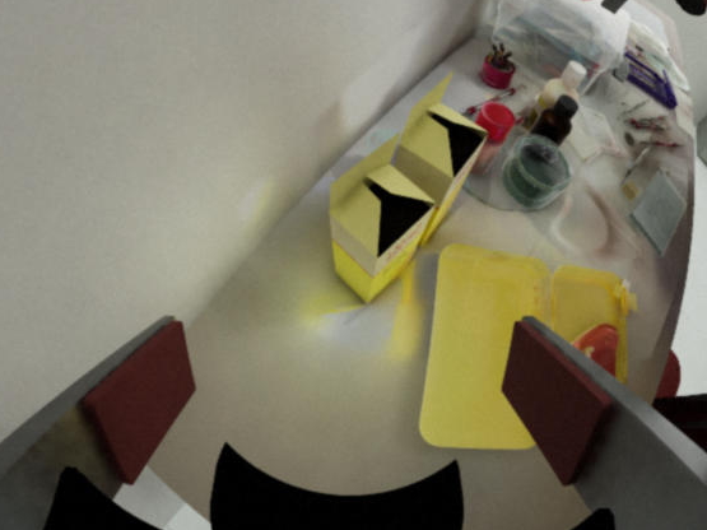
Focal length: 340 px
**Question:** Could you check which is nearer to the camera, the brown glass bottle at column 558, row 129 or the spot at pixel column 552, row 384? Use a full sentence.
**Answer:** Of the two, the brown glass bottle at column 558, row 129 and the spot at pixel column 552, row 384, the one nearest the camera is the spot at pixel column 552, row 384.

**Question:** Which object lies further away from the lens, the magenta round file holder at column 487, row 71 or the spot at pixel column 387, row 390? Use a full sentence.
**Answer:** Comparing the magenta round file holder at column 487, row 71 with the spot at pixel column 387, row 390, the object at greater depth is the magenta round file holder at column 487, row 71.

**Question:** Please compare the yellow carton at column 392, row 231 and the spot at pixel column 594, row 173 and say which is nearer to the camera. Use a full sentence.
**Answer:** Between the yellow carton at column 392, row 231 and the spot at pixel column 594, row 173, the one closer to the camera is the yellow carton at column 392, row 231.

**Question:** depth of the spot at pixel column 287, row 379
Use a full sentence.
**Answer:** Measured from the camera, the spot at pixel column 287, row 379 is 0.275m away.

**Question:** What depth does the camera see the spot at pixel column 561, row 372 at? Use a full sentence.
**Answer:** The spot at pixel column 561, row 372 sits 0.062m from the camera.

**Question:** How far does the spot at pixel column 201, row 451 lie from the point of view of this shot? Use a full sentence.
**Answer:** Along the camera's viewing axis, the spot at pixel column 201, row 451 is 0.249m out.

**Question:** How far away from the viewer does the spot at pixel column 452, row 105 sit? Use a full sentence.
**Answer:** The spot at pixel column 452, row 105 lies at roughly 0.381m from the camera.

